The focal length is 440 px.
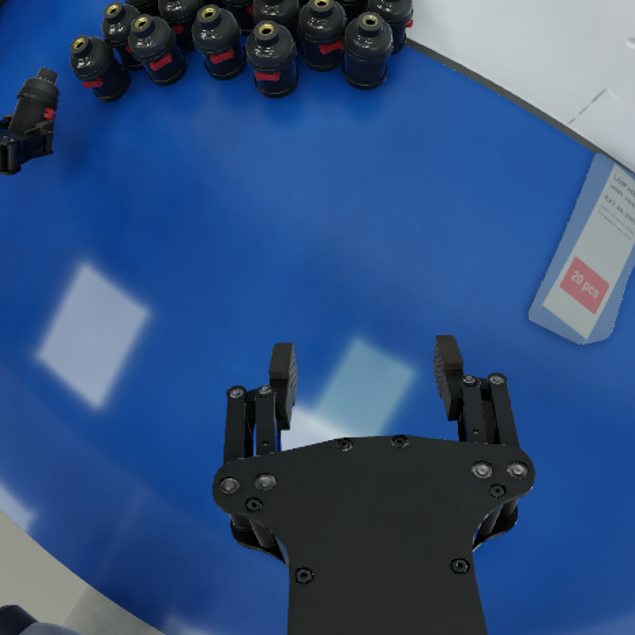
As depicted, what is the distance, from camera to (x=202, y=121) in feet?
1.12

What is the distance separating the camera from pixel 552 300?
0.32m

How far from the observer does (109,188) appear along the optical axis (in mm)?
344

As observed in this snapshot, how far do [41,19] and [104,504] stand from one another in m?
0.52

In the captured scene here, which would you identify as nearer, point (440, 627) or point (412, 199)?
point (440, 627)

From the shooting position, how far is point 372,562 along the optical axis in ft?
0.31

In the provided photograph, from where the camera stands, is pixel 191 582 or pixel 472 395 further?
pixel 191 582

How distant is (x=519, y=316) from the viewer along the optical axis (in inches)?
12.83

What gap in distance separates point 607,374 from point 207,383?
33.5 centimetres

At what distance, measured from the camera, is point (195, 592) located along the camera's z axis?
0.33 metres

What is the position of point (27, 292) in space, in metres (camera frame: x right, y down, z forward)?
(-0.270, -0.011, 0.346)

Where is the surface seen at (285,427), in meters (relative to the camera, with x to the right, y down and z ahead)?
(-0.012, 0.040, 0.155)

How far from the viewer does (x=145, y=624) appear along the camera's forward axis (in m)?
0.48

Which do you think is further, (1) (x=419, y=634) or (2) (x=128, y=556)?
(2) (x=128, y=556)

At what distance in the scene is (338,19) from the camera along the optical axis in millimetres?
275

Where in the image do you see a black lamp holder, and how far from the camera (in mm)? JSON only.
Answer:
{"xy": [324, 49], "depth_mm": 298}

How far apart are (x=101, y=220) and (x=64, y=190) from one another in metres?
0.06

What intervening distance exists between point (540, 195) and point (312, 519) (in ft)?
1.08
